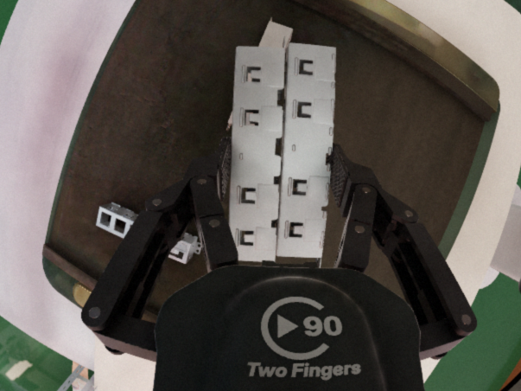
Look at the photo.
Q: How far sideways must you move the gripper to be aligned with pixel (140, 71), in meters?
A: It comes to 0.166m left.
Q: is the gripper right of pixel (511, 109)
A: no
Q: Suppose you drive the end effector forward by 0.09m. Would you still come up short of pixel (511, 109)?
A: yes
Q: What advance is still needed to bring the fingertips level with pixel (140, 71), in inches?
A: 7.4in from the fingertips.
